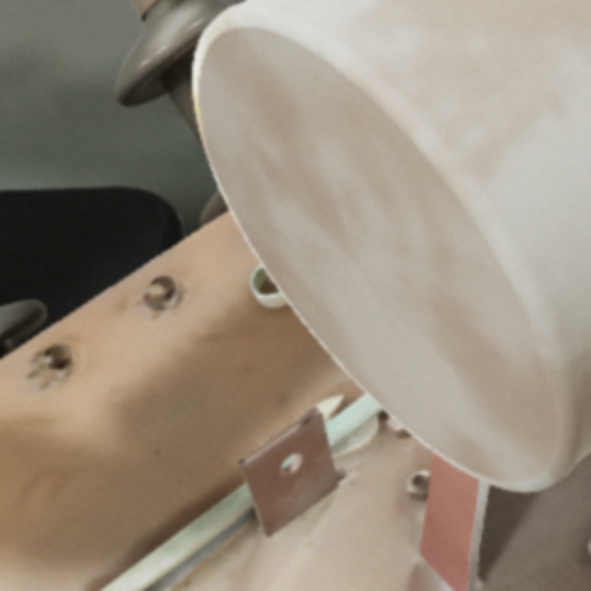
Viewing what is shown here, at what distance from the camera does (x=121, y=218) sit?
1464 millimetres

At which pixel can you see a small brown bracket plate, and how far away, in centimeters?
[292,482], 74.6 centimeters

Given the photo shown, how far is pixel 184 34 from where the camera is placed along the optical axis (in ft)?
3.150

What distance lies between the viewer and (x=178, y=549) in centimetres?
74.3

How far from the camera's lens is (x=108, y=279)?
1.413m

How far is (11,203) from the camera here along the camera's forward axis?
1.504 meters

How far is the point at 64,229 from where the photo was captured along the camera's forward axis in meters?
1.468

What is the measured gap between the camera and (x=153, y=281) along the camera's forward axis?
2.889 feet
